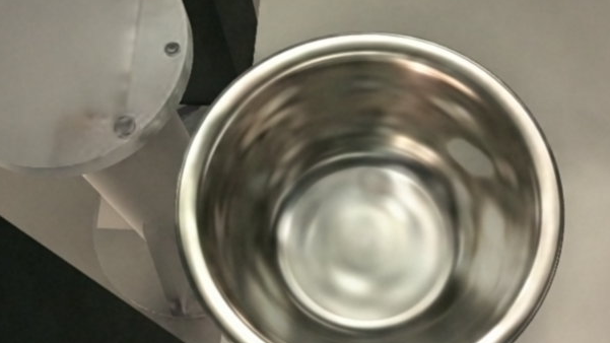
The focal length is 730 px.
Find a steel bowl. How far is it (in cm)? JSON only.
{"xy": [305, 259], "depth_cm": 29.8}
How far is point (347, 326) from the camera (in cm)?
29.0
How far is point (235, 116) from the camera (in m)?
0.27
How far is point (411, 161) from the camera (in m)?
0.30
